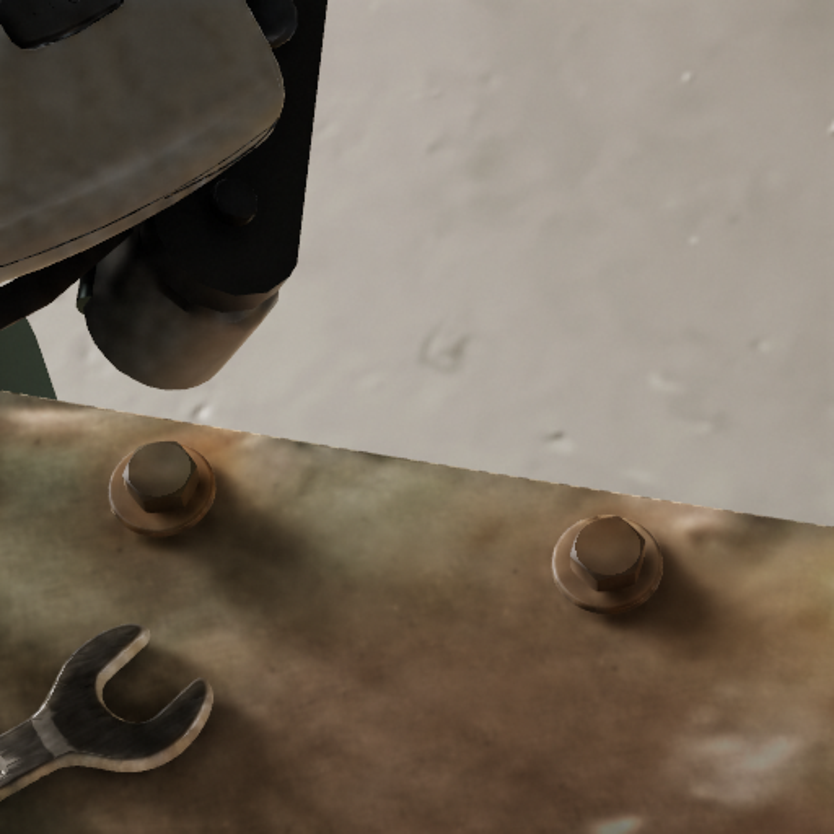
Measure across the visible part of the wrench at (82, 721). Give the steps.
Actual size ≈ 2.6 cm
Opposite edges: (49, 692), (139, 771)
Size in the image = √((139 − 49)² + (771 − 692)²) = 120 px
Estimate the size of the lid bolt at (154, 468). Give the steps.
Actual size ≈ 1.7 cm
Opposite edges: (137, 448), (185, 505)
Size in the image = √((185 − 137)² + (505 − 448)²) = 75 px
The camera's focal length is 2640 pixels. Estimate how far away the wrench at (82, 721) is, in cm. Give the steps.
Distance = focal length × actual size / size in the image = 2640 × 2.6 / 120 = 57.2 cm
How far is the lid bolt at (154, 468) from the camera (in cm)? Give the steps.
Distance = focal length × actual size / size in the image = 2640 × 1.7 / 75 = 59.8 cm
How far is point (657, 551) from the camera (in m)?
0.57
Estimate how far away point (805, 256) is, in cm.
185.7
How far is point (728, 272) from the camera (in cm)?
185.7
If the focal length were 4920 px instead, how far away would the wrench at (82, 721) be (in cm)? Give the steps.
Distance = focal length × actual size / size in the image = 4920 × 2.6 / 120 = 106.6 cm
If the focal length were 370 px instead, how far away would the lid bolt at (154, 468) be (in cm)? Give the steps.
Distance = focal length × actual size / size in the image = 370 × 1.7 / 75 = 8.4 cm
